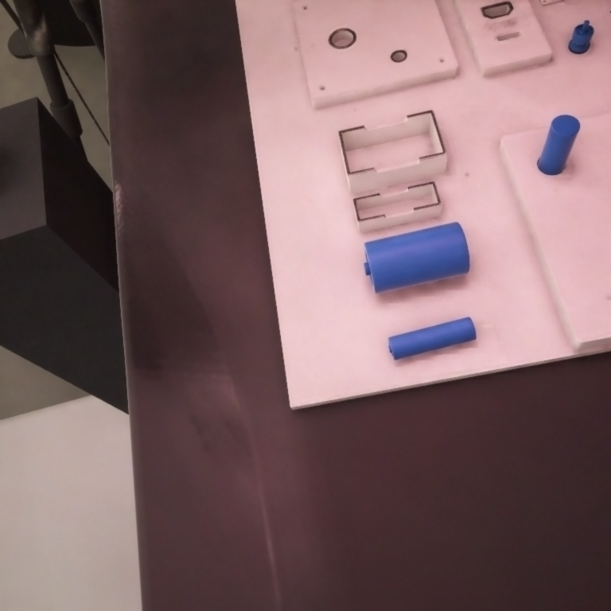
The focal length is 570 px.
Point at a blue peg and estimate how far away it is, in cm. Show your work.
Position in the image: (553, 146)
Edge pixels: (549, 174), (569, 115)
Apparent size = √((569 - 549)² + (174 - 115)²) = 62 px
Physical size ≈ 3.9 cm
Depth = focal length · physical size / apparent size = 570 · 3.9 / 62 = 35.9 cm
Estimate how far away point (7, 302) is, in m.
0.52
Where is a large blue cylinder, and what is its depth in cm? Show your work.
Position in the image: (426, 249)
Edge pixels: (364, 269), (467, 246)
Apparent size = √((467 - 364)² + (269 - 246)²) = 106 px
Physical size ≈ 6.2 cm
Depth = focal length · physical size / apparent size = 570 · 6.2 / 106 = 33.3 cm
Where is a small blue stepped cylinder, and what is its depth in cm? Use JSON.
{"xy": [585, 33], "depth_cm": 40.6}
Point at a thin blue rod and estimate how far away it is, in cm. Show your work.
Position in the image: (399, 344)
Edge pixels: (389, 349), (474, 327)
Apparent size = √((474 - 389)² + (349 - 327)²) = 88 px
Physical size ≈ 5.1 cm
Depth = focal length · physical size / apparent size = 570 · 5.1 / 88 = 33.0 cm
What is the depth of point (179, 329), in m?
0.39
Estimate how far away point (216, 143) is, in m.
0.45
